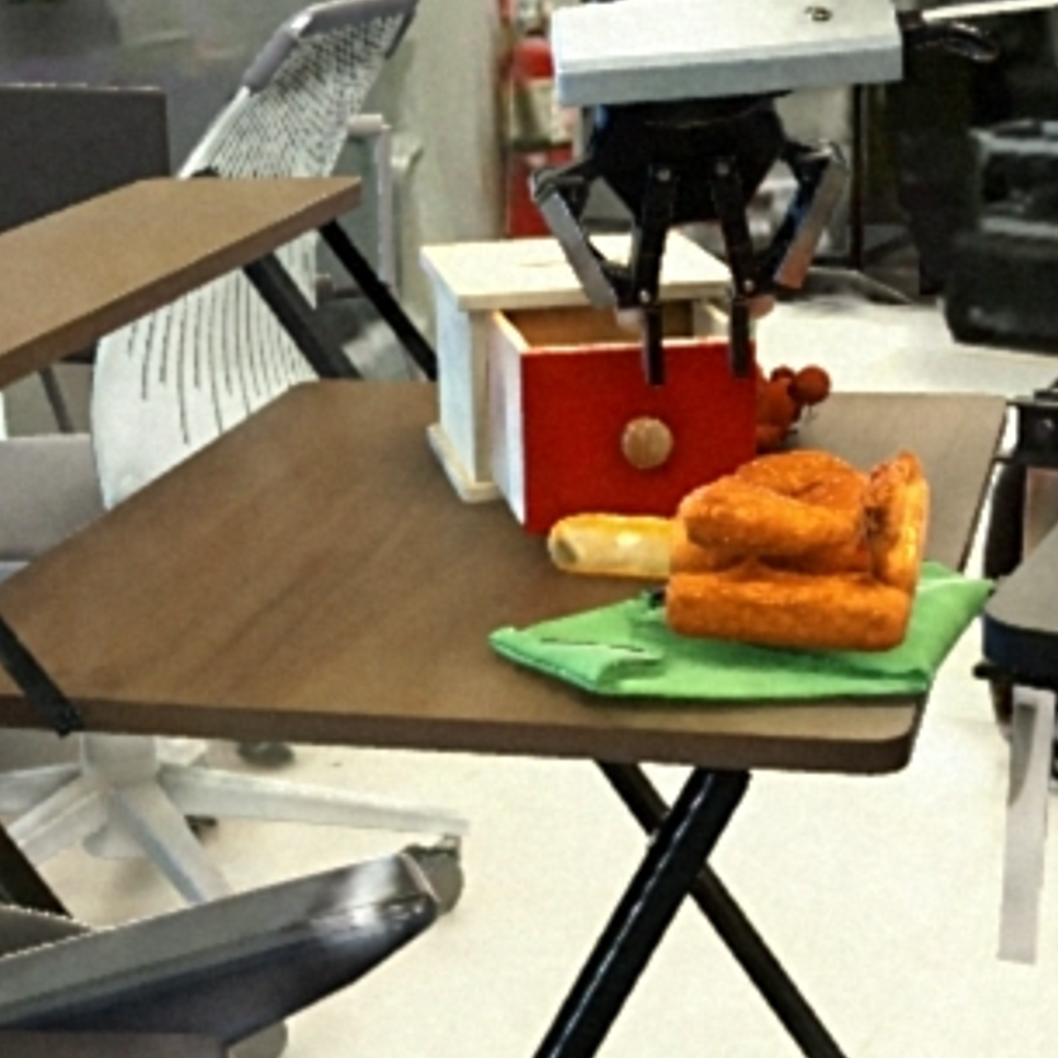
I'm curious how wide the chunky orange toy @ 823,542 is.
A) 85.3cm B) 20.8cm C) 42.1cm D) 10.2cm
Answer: D) 10.2cm
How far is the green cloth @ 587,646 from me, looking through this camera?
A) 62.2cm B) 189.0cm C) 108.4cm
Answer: C) 108.4cm
